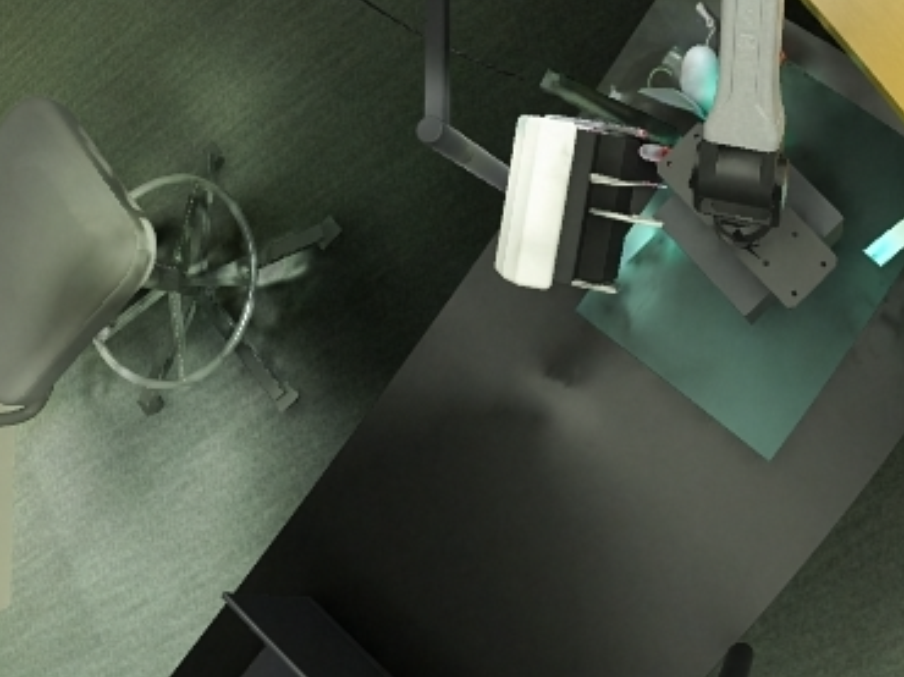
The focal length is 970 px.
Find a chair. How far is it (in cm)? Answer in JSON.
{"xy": [72, 270], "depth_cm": 155.4}
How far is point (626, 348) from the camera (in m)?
1.06
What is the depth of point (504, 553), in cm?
111.0
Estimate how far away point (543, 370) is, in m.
1.12
